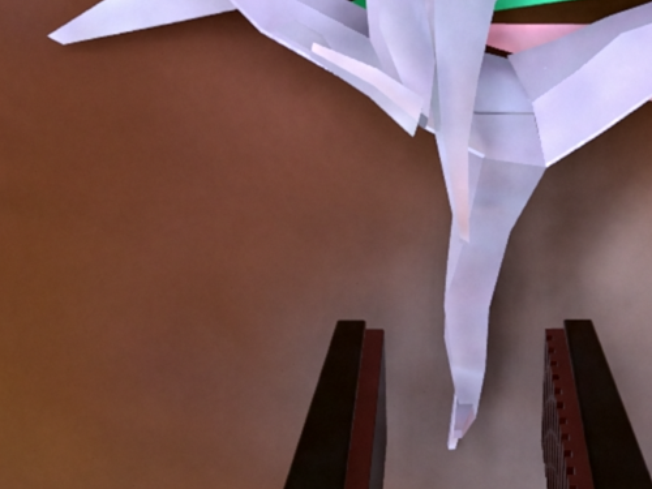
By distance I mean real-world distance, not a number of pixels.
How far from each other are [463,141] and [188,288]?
8.6 cm

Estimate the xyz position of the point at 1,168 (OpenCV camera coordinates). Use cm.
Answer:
(-5.8, -1.4, 23.6)

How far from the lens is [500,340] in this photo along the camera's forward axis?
0.230 metres

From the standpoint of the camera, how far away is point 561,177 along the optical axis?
0.707 feet

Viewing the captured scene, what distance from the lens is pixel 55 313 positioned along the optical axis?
246mm

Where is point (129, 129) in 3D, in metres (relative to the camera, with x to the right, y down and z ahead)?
(-0.034, -0.020, 0.228)

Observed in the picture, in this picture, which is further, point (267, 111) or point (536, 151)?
point (267, 111)

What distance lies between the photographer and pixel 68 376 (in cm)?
25.2

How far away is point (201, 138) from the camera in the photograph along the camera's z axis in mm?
226

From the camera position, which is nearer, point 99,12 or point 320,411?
point 320,411

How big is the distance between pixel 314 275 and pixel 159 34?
0.166ft

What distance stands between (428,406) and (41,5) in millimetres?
100

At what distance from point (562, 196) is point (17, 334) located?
108 millimetres

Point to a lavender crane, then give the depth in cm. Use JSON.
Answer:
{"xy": [597, 58], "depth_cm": 18.7}

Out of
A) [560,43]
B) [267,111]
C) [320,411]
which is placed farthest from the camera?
[267,111]

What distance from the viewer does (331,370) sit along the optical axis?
0.187m

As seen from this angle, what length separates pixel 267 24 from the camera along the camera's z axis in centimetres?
18.5

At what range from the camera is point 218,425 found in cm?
25.0
